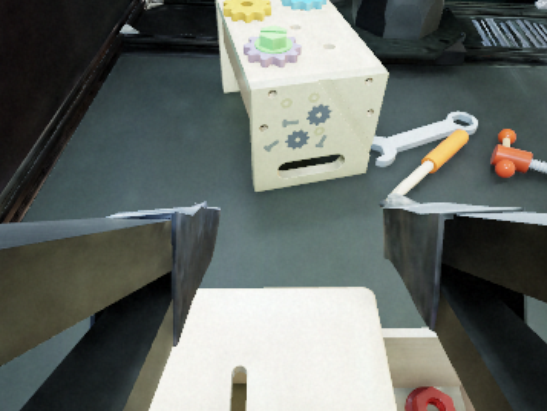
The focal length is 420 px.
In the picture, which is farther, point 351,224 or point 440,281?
point 351,224

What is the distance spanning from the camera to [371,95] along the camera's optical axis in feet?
1.258

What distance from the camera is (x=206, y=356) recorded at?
0.219m

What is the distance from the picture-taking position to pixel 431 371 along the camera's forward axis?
27.8cm

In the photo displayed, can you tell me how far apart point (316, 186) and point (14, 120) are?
12.58 inches

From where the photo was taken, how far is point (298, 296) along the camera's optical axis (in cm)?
24.1

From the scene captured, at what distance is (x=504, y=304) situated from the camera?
7.4 cm

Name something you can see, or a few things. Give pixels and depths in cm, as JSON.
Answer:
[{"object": "wooden toy", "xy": [345, 112], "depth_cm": 39.4}, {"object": "green screw", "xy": [273, 40], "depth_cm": 36.5}, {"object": "orange screwdriver", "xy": [442, 149], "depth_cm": 46.3}]

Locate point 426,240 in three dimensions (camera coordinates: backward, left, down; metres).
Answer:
(-0.077, -0.028, 0.006)

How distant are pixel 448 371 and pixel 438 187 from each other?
0.225 meters

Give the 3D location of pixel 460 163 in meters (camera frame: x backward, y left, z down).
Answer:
(-0.478, -0.216, -0.049)

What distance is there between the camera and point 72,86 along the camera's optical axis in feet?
1.828

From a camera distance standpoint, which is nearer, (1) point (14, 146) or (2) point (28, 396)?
(2) point (28, 396)

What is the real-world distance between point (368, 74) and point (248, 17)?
0.147 metres

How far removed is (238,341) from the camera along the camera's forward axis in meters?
0.224

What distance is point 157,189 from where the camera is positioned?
1.469ft

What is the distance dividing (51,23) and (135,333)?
21.06 inches

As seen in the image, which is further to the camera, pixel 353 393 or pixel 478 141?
pixel 478 141
